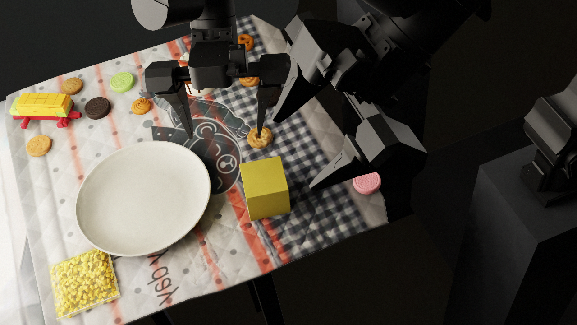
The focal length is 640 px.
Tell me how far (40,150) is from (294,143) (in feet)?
1.31

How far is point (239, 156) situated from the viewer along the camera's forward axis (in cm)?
96.8

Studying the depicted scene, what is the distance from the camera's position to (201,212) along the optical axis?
0.88 m

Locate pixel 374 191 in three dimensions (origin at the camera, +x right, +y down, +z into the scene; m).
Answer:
(0.121, 0.040, 0.901)

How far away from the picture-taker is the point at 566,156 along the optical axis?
762mm

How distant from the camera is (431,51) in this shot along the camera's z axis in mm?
533

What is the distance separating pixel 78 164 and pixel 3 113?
0.747 feet

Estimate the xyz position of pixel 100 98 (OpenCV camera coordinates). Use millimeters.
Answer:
(-311, -105, 1057)

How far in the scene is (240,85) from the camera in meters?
1.06

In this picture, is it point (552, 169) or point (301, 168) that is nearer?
point (552, 169)

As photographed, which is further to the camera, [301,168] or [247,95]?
[247,95]

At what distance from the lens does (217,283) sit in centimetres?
84.5

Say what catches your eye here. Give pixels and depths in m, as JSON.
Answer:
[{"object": "green round disc", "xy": [125, 79], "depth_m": 1.078}, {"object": "golden round cookie", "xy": [36, 148], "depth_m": 1.010}, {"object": "white plate", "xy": [156, 178], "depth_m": 0.952}, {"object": "orange cookie", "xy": [144, 104], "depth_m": 1.039}, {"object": "yellow cube", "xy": [258, 193], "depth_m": 0.852}]

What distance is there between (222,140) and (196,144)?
0.137ft

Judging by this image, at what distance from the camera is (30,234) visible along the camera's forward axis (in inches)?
36.30

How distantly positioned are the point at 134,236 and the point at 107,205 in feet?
0.24

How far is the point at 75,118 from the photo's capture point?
103.9cm

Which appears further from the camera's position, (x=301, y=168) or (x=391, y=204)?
(x=391, y=204)
